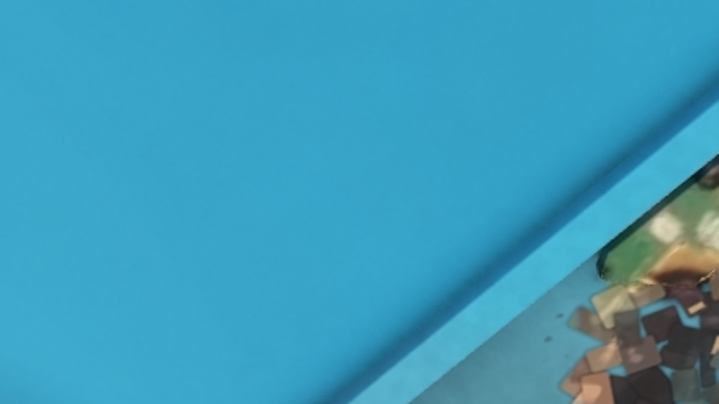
Operator: what is distance between pixel <430, 319> and pixel <317, 144>
Use centimeters.
Robot: 2.8
Operator: Camera-to-pixel <122, 257> range, in centimeters?
Robot: 21.3
Operator: How far away does pixel <317, 144> sit from the point where this was shot, in centimeters?
Robot: 20.8
Operator: Find the distance between pixel <453, 97> and pixel <122, 257>. Use centimeters.
Robot: 4.5
Operator: Find the distance between pixel <430, 319> and the camera. Use centimeters.
Robot: 21.7
Operator: Pixel <453, 97> is less than 30 cm from camera, true? Write 1 for yes and 0 for no.
Robot: 1
